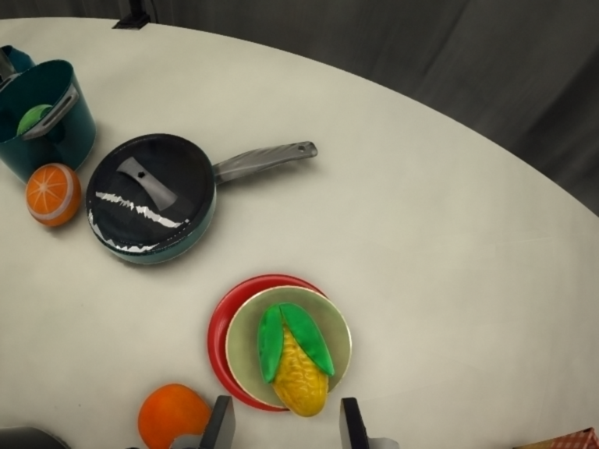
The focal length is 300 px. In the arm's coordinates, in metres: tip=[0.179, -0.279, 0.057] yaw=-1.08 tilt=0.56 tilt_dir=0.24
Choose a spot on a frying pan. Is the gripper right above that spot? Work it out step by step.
Frying pan: pixel (294, 153)
Spot straight below the gripper: (277, 395)
Gap right in the image ~ 0.010 m
Gap up in the image ~ 0.195 m
Image right, in the arm's axes = (cos(yaw), sin(yaw)) = (cos(-1.08), sin(-1.08)) = (0.471, -0.882)
Image up, in the arm's axes = (-sin(yaw), cos(yaw)) = (0.882, 0.471)
Move = gap right * image right + gap up * image up = 0.010 * (0.471, -0.882) + 0.195 * (0.882, 0.471) = (0.177, 0.083) m
New position = tip + move = (0.179, -0.279) + (0.177, 0.083) = (0.356, -0.196) m
Length of the move = sqrt(0.177**2 + 0.083**2) = 0.195 m
Lined up (within 0.02 m)? 0.195 >= 0.02, so no
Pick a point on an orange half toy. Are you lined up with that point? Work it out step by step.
Orange half toy: pixel (49, 206)
Spot straight below the gripper: (277, 395)
Gap right in the image ~ -0.199 m
Gap up in the image ~ 0.124 m
Image right, in the arm's axes = (cos(yaw), sin(yaw)) = (cos(-1.08), sin(-1.08)) = (0.471, -0.882)
Image up, in the arm's axes = (-sin(yaw), cos(yaw)) = (0.882, 0.471)
Move = gap right * image right + gap up * image up = -0.199 * (0.471, -0.882) + 0.124 * (0.882, 0.471) = (0.016, 0.234) m
New position = tip + move = (0.179, -0.279) + (0.016, 0.234) = (0.195, -0.045) m
Length of the move = sqrt(0.016**2 + 0.234**2) = 0.235 m
Lined up (within 0.02 m)? 0.235 >= 0.02, so no
